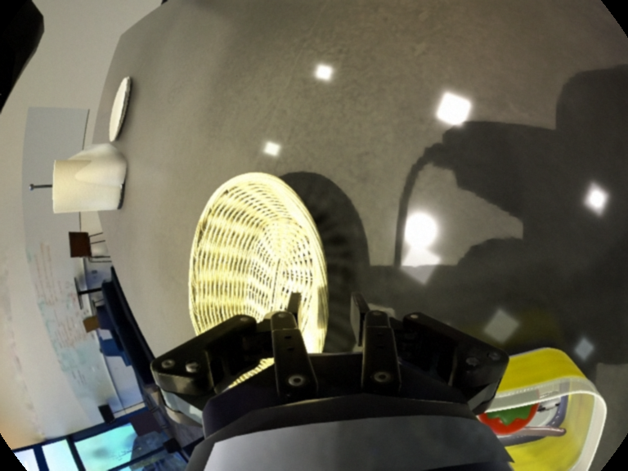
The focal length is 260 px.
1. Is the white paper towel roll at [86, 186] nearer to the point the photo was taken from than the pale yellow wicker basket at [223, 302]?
No.
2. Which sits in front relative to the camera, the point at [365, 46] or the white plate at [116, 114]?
It's the point at [365, 46].
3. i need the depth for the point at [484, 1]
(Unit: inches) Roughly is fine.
Close to 4 in.
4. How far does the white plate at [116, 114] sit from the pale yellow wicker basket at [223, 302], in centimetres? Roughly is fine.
88 cm or so.
